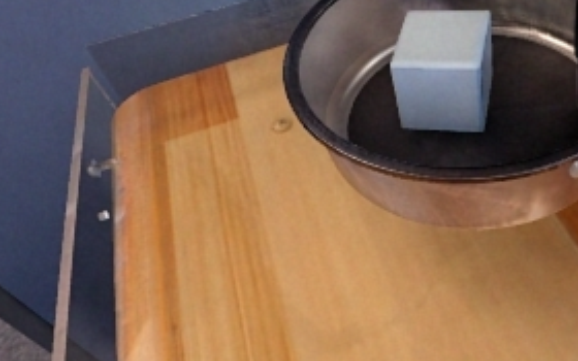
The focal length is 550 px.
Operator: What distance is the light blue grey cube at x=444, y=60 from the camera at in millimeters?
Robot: The camera is 130 mm from the light blue grey cube at x=444, y=60.
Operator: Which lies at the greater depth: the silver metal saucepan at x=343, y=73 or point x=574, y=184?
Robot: the silver metal saucepan at x=343, y=73
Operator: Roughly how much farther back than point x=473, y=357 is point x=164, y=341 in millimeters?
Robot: 33 mm more distance.
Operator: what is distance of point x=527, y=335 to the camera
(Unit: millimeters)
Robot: Around 147 mm.
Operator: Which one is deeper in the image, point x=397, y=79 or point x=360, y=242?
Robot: That would be point x=360, y=242.
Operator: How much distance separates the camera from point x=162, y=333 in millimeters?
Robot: Close to 184 mm.
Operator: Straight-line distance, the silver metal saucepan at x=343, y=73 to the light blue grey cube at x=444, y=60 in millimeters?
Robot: Approximately 44 mm.
